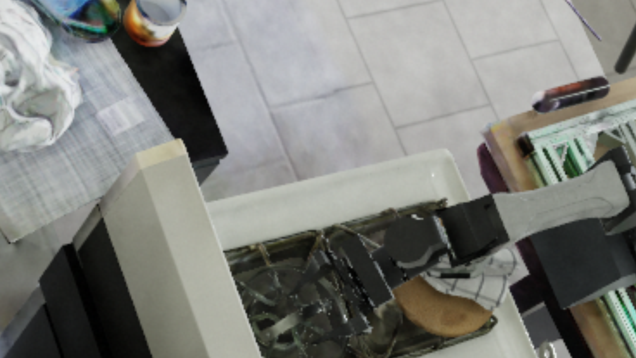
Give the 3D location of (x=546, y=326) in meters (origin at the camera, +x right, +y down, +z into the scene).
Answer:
(0.520, 0.334, 2.944)

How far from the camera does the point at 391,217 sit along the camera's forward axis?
1935 millimetres

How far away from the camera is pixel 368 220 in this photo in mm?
1916

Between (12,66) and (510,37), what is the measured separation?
1825 millimetres

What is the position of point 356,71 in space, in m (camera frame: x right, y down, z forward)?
(0.094, -0.260, 3.172)

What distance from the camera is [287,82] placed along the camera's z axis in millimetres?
3075

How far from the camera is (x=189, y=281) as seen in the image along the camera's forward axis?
1.467 metres

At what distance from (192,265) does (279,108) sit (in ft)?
5.207

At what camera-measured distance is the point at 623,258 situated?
2.092 metres

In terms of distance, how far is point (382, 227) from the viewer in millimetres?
1943

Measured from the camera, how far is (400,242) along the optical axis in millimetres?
1591

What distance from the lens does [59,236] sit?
2.683 metres

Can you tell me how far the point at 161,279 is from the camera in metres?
1.510

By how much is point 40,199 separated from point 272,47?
4.245 feet

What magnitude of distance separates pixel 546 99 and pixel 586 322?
1.327 feet

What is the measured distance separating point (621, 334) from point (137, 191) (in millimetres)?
1052

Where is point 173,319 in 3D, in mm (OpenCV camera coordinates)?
(-168, 163, 1503)
